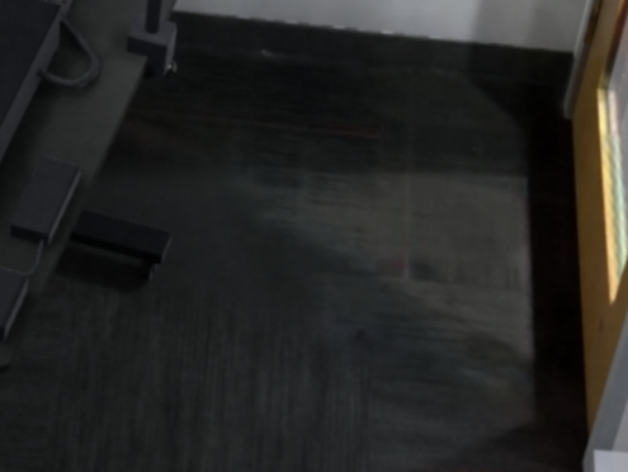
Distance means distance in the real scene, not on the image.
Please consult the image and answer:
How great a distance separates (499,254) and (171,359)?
2.432ft

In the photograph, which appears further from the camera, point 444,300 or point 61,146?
point 444,300

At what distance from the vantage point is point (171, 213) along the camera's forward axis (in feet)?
17.757

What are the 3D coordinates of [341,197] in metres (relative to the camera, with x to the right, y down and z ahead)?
(0.058, -0.080, 5.497)

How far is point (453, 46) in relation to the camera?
5.727m

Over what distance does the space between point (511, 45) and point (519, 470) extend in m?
1.083

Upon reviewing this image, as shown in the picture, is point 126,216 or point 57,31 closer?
point 57,31

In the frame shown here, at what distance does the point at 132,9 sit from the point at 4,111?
0.417 meters

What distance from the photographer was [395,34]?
5708 mm

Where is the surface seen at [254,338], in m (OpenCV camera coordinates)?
(-0.117, 0.200, 5.212)

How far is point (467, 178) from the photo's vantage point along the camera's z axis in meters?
5.575

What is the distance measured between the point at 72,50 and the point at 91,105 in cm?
13.6

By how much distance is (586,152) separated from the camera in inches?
215.83

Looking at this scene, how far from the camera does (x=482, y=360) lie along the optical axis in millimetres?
5238

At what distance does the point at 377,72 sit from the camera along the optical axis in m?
5.762

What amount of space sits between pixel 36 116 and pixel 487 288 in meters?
1.334

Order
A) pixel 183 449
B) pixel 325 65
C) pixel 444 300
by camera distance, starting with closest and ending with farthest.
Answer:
pixel 183 449 < pixel 444 300 < pixel 325 65

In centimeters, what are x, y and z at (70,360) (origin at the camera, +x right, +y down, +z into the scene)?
(-46.8, 24.0, 512.2)

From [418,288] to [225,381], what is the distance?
47.2cm

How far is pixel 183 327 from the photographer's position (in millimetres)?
5210

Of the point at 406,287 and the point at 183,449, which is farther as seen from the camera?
the point at 406,287

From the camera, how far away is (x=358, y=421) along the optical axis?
16.729 ft

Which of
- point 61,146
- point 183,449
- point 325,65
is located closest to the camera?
point 61,146
